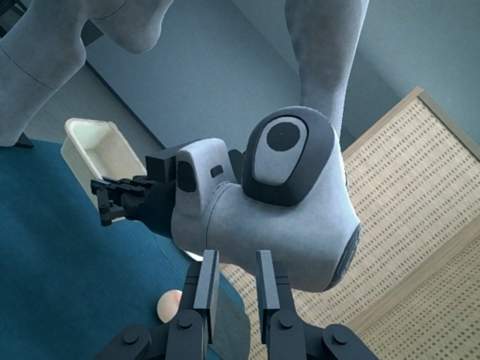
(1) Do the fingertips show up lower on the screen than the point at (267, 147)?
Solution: Yes.
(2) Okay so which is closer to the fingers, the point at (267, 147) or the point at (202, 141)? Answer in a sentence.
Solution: That's the point at (267, 147).
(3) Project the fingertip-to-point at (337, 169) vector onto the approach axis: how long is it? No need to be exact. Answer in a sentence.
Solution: I'd say 14 centimeters.
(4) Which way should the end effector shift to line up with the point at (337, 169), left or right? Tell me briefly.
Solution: Going by the photo, right.
